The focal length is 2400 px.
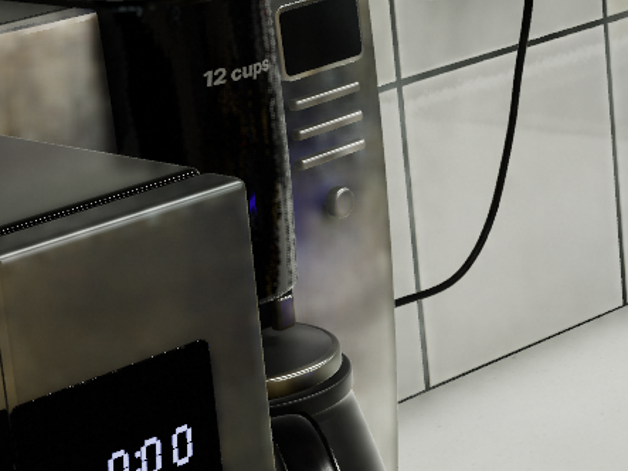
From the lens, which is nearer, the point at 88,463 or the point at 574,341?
the point at 88,463

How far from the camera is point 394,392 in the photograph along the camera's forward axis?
1.073 meters

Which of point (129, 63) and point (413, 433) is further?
point (413, 433)

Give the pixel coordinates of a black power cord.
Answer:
(505, 165)

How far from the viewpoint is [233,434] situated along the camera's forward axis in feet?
2.542

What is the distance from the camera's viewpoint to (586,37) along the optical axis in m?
1.609

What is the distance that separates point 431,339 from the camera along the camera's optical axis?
1.538 meters

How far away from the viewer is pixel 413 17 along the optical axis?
4.887ft

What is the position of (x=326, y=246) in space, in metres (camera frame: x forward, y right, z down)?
(1.023, 0.005, 0.005)

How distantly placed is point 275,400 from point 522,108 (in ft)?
2.174

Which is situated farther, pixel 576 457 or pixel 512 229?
pixel 512 229

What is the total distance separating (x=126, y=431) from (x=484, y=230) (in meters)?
0.707

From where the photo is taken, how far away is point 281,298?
0.972 meters

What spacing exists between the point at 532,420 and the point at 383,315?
0.436 meters

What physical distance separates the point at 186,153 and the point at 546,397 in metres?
0.632

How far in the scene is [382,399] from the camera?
3.499 ft

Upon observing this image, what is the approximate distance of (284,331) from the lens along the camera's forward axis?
99.6 cm

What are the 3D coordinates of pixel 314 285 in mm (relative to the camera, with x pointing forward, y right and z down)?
(1021, 0, 21)
